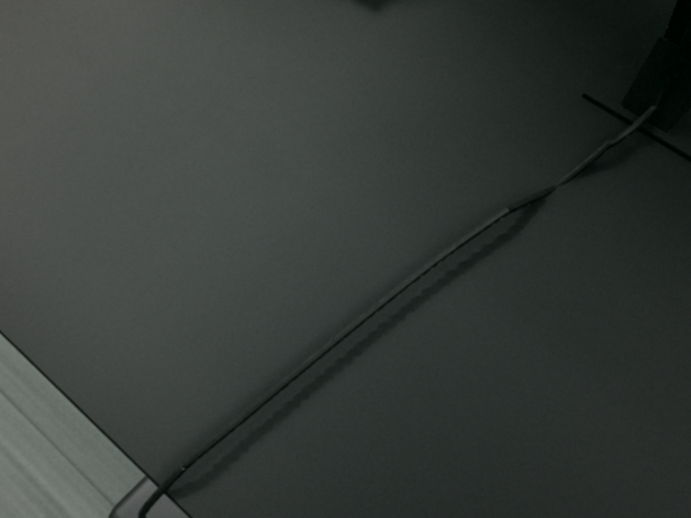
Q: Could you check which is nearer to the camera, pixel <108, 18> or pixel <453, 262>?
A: pixel <453, 262>
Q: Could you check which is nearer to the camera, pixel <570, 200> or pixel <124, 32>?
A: pixel <570, 200>
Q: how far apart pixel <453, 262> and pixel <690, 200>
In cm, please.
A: 14.4
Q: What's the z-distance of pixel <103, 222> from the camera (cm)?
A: 55.3
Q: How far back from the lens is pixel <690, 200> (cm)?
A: 54.3
